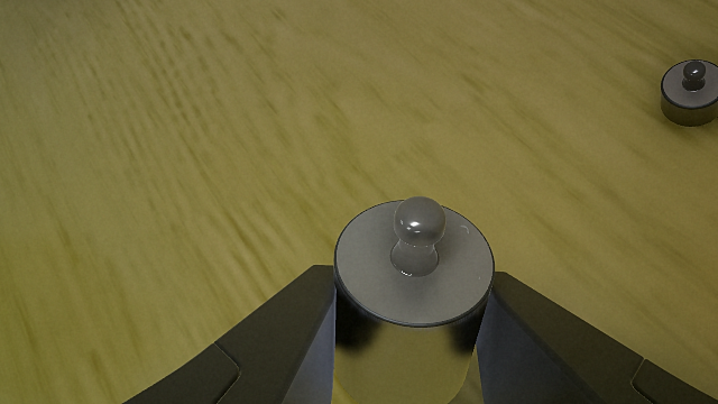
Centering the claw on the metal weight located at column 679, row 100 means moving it 7 centimetres to the right and 2 centimetres up.
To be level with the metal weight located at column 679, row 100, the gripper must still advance 6 centimetres.
